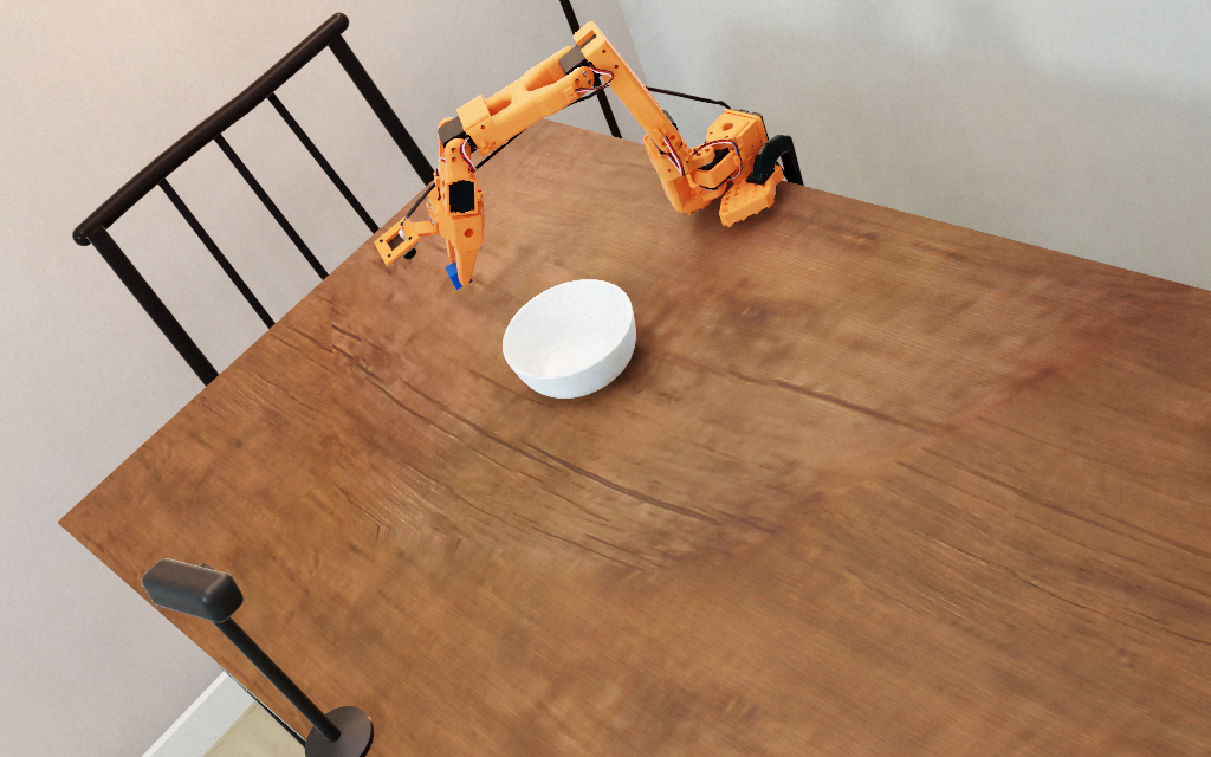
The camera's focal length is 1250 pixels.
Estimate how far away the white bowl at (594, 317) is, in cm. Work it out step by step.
Physical size: about 13.2 cm
Edges: (513, 369), (632, 310)
Size in pixels = sqrt((632 - 513)^2 + (369 - 310)^2) = 133 px
Distance = focal length * physical size / size in pixels = 1250 * 13.2 / 133 = 124.1 cm
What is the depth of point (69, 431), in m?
1.70
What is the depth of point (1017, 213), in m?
1.93
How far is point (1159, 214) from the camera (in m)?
1.75
